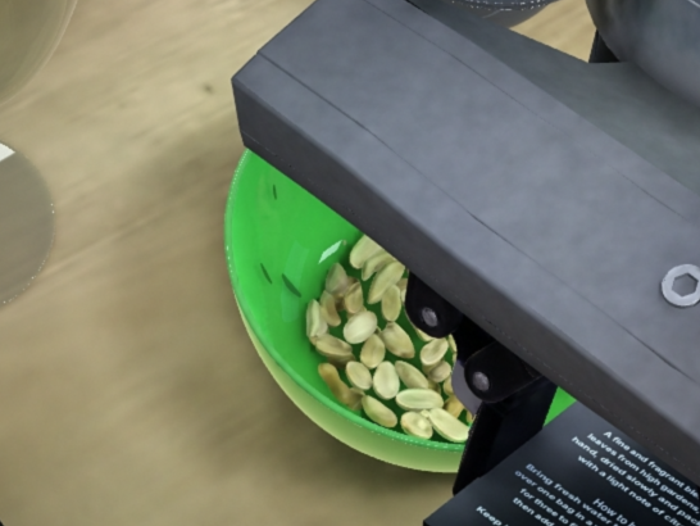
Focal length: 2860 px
**What is the true 3D distance from the peanut at (316, 313) to the point at (373, 340)?**
2.2cm

**What's the distance to the peanut at (316, 313) from the camera position?**
99.7cm

**the point at (640, 84) vs the point at (391, 331), which is further away**
the point at (391, 331)

**Checking: how far is the point at (440, 377) from the point at (622, 475)?**
31.4cm

**Could you estimate how far the point at (490, 479) is from the camera?**
68.0cm

**Camera distance of the point at (389, 361)?**
100.1cm

**Compare the point at (622, 475) with the point at (373, 340): which one is closer to the camera?**
the point at (622, 475)

